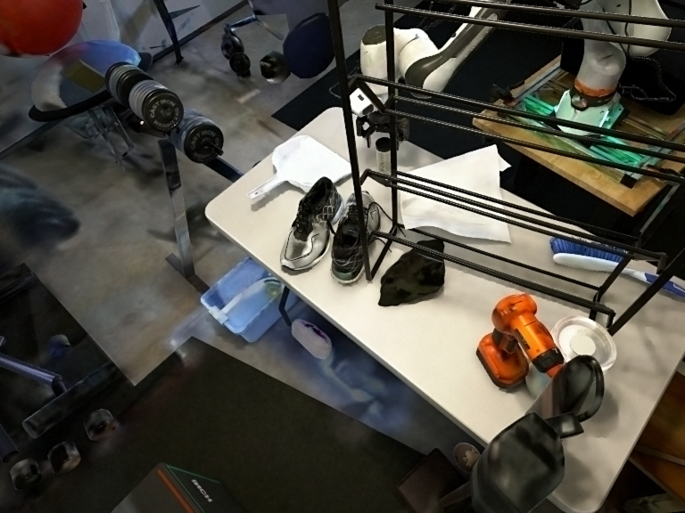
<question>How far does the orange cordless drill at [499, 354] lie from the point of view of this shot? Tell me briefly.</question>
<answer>Around 0.91 metres.</answer>
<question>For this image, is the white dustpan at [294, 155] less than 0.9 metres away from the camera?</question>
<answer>no</answer>
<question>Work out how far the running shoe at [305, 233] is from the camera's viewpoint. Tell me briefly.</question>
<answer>Looks like 1.15 metres.</answer>
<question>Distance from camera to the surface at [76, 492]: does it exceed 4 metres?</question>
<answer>no</answer>
